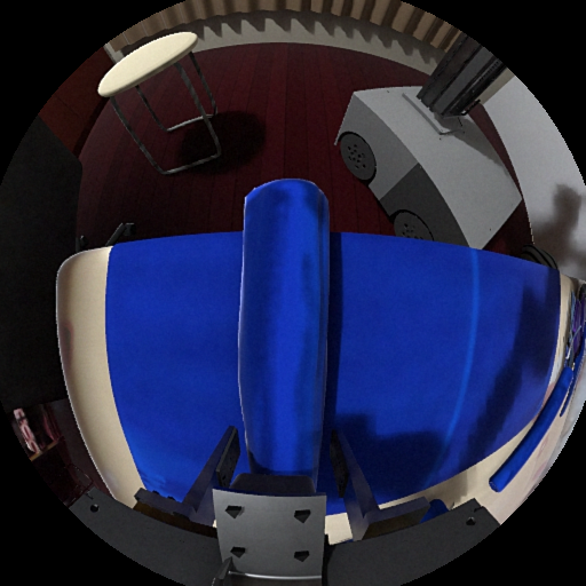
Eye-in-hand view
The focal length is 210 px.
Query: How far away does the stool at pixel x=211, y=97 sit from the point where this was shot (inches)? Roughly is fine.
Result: 23in
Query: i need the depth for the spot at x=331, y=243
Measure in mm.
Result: 149mm
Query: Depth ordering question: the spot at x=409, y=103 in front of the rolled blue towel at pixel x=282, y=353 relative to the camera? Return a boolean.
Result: False
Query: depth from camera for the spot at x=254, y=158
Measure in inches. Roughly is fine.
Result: 28in
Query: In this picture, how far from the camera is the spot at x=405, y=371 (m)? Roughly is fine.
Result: 0.15m
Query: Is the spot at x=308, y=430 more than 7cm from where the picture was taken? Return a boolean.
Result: True
